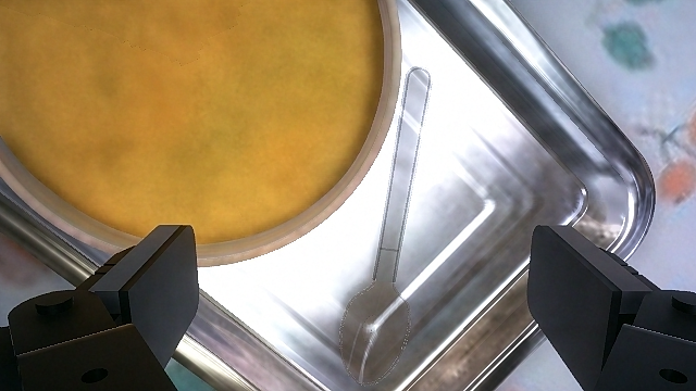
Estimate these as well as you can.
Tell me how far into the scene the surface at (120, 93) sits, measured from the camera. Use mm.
153 mm.
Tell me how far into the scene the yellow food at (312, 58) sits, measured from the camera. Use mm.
155 mm.
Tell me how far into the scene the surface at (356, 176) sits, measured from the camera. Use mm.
153 mm.
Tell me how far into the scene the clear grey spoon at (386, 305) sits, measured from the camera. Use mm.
222 mm.
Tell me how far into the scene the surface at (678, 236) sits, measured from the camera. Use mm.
238 mm.
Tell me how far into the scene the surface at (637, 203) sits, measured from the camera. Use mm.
211 mm.
